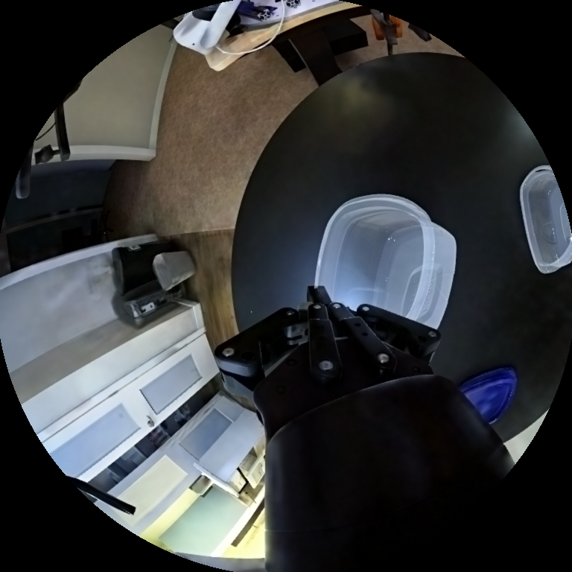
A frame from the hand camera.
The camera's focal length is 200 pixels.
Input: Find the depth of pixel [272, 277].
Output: 368 millimetres
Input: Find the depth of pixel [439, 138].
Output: 176 millimetres
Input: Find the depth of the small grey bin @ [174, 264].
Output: 1374 millimetres
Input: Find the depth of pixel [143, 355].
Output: 1157 millimetres
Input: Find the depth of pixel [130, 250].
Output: 1258 millimetres
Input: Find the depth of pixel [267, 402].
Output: 65 millimetres
